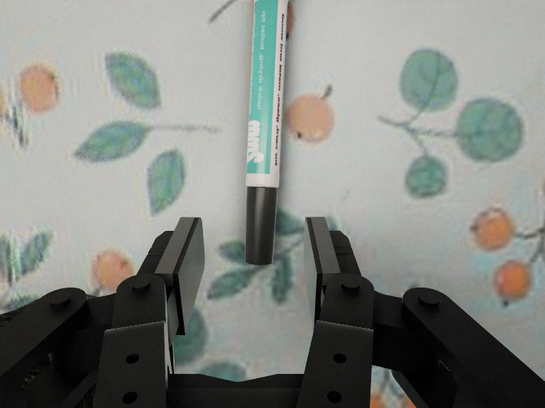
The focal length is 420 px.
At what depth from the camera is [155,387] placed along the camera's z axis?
0.07m

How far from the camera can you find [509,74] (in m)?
0.21

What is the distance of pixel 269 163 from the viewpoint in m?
0.20

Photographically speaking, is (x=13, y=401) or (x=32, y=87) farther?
(x=32, y=87)

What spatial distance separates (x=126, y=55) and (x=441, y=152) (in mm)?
167

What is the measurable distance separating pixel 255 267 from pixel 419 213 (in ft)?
0.29

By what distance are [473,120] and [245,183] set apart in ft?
0.40

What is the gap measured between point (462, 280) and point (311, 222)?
0.12m

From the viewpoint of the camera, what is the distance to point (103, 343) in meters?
0.08

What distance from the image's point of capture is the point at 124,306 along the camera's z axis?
0.335ft

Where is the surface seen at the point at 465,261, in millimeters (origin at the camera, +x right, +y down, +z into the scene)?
(99, 30, 216)

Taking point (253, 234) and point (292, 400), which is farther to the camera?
point (253, 234)

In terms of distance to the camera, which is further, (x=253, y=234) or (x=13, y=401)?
(x=253, y=234)

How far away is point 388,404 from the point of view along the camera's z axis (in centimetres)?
21.8

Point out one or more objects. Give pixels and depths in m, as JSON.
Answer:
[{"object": "white teal marker", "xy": [268, 173], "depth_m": 0.200}]

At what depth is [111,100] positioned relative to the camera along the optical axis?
214 millimetres

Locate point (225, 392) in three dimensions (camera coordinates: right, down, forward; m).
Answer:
(-0.009, 0.036, 0.081)

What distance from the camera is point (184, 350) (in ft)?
0.71
